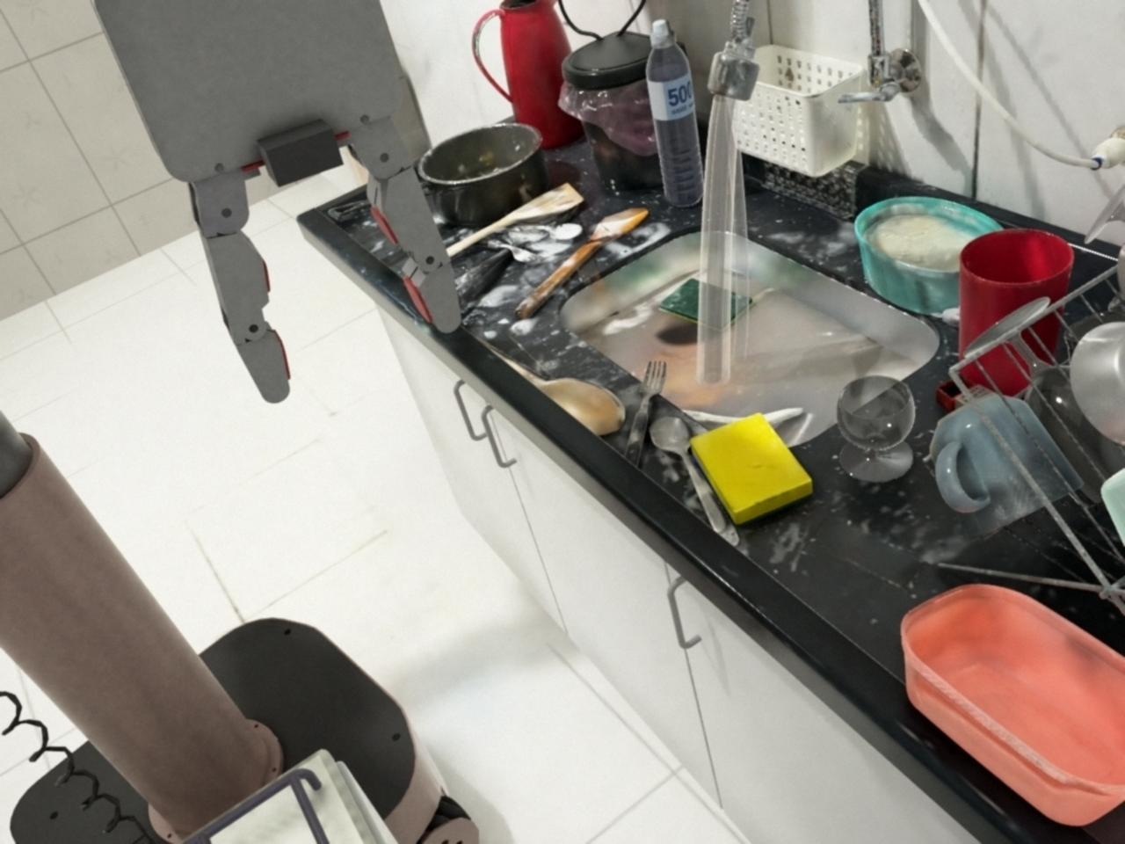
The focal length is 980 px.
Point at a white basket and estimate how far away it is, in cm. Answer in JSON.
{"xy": [834, 122], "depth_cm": 110.4}
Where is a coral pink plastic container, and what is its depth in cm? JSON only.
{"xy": [1033, 736], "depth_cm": 64.4}
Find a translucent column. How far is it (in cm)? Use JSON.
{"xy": [724, 140], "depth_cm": 94.5}
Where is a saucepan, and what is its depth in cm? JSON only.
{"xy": [479, 184], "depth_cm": 135.1}
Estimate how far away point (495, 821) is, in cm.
151.6
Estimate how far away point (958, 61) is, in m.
0.853
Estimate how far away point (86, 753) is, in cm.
147.0
